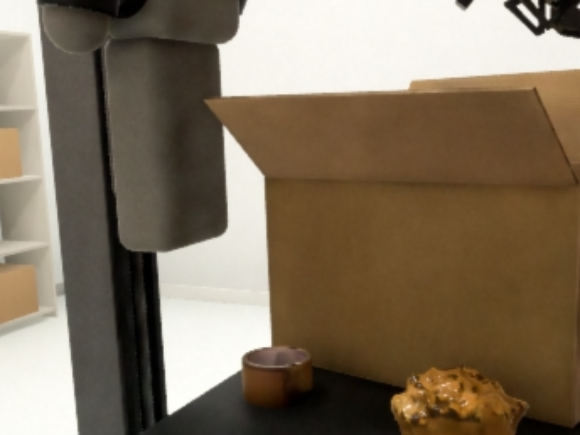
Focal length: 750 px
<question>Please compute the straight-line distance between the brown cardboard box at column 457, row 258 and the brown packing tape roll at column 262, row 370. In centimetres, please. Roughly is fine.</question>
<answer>about 25cm</answer>
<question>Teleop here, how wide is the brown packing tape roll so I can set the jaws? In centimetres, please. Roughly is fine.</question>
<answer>about 8cm</answer>
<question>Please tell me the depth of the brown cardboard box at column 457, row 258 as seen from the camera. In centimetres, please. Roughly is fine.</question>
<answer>about 82cm</answer>
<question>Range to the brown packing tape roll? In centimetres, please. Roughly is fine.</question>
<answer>about 85cm</answer>
